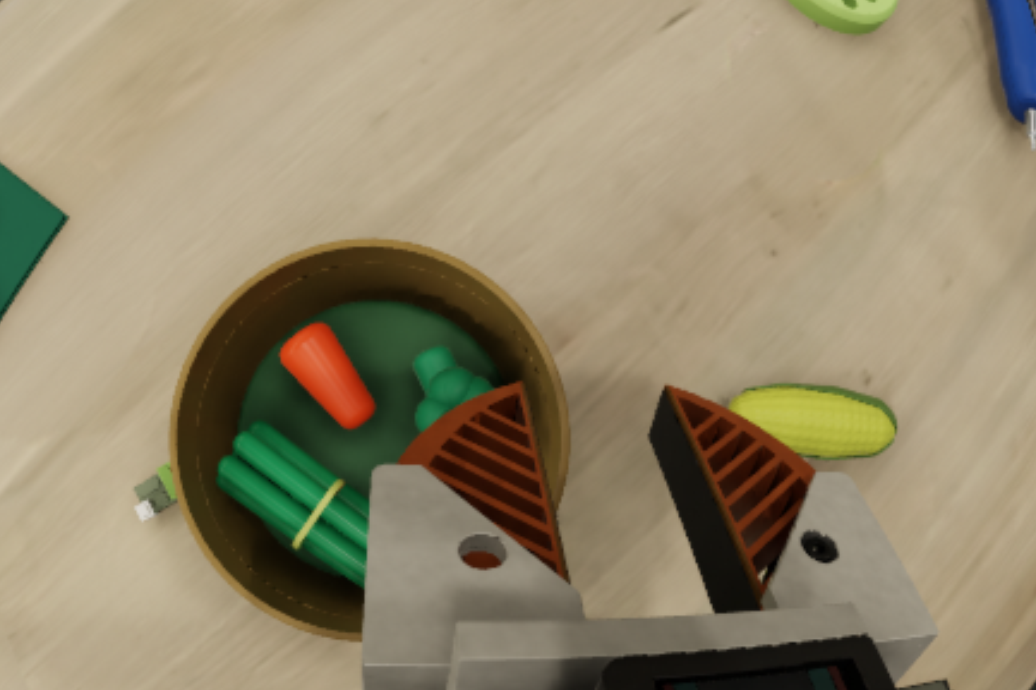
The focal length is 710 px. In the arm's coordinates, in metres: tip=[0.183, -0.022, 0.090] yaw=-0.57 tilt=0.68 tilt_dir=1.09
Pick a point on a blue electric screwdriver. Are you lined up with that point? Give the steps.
Blue electric screwdriver: pixel (1013, 20)
Going straight down, the gripper lands at: (569, 434)
Error right in the image: about 0.320 m
Error up in the image: about 0.267 m
Image right, in the arm's axes = (cos(yaw), sin(yaw)) = (cos(-0.57), sin(-0.57)) = (0.842, -0.540)
Image up, in the arm's axes = (-sin(yaw), cos(yaw)) = (0.540, 0.842)
Move = error right * image right + error up * image up = 0.320 * (0.842, -0.540) + 0.267 * (0.540, 0.842) = (0.414, 0.052) m
Goal = tip + move = (0.183, -0.022) + (0.414, 0.052) = (0.597, 0.030) m
Length of the move = sqrt(0.414^2 + 0.052^2) = 0.417 m
Lined up (within 0.02 m)? 0.417 >= 0.02, so no
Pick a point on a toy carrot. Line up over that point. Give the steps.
Toy carrot: pixel (320, 348)
Going straight down, the gripper lands at: (569, 434)
Error right in the image: about -0.085 m
Error up in the image: about 0.029 m
Image right, in the arm's axes = (cos(yaw), sin(yaw)) = (cos(-0.57), sin(-0.57)) = (0.842, -0.540)
Image up, in the arm's axes = (-sin(yaw), cos(yaw)) = (0.540, 0.842)
Move = error right * image right + error up * image up = -0.085 * (0.842, -0.540) + 0.029 * (0.540, 0.842) = (-0.056, 0.070) m
Goal = tip + move = (0.183, -0.022) + (-0.056, 0.070) = (0.127, 0.048) m
Length of the move = sqrt((-0.056)^2 + 0.070^2) = 0.090 m
Lined up before moving (within 0.02 m)? 0.090 >= 0.02, so no
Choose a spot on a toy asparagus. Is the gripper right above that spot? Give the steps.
Toy asparagus: pixel (286, 506)
Going straight down, the gripper lands at: (569, 434)
Error right in the image: about -0.096 m
Error up in the image: about -0.027 m
Image right, in the arm's axes = (cos(yaw), sin(yaw)) = (cos(-0.57), sin(-0.57)) = (0.842, -0.540)
Image up, in the arm's axes = (-sin(yaw), cos(yaw)) = (0.540, 0.842)
Move = error right * image right + error up * image up = -0.096 * (0.842, -0.540) + (-0.027) * (0.540, 0.842) = (-0.095, 0.029) m
Goal = tip + move = (0.183, -0.022) + (-0.095, 0.029) = (0.088, 0.007) m
Length of the move = sqrt((-0.095)^2 + 0.029^2) = 0.099 m
Lined up (within 0.02 m)? 0.099 >= 0.02, so no
